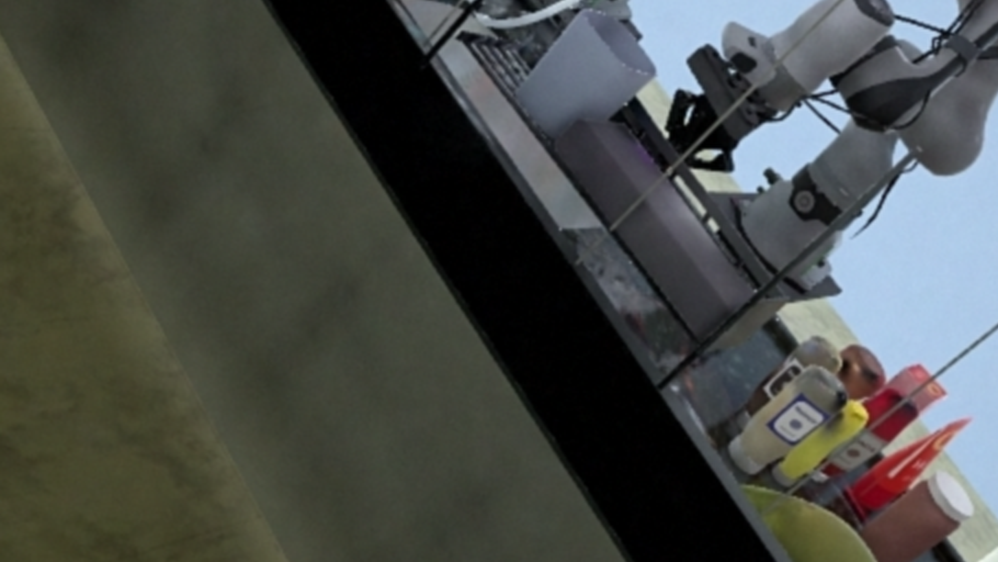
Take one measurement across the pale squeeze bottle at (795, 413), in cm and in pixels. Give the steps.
Actual span ≈ 14.3 cm
Opposite edges: (749, 456), (835, 377)
Span in the image = √((835 − 749)² + (456 − 377)²) = 117 px
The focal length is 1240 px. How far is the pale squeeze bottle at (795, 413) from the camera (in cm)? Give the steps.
Depth = focal length × actual span / span in the image = 1240 × 14.3 / 117 = 151.6 cm
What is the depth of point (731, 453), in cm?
150.2
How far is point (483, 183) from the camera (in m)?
1.333
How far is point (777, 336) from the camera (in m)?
1.837
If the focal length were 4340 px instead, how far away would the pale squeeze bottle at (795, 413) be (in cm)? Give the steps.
Depth = focal length × actual span / span in the image = 4340 × 14.3 / 117 = 530.4 cm
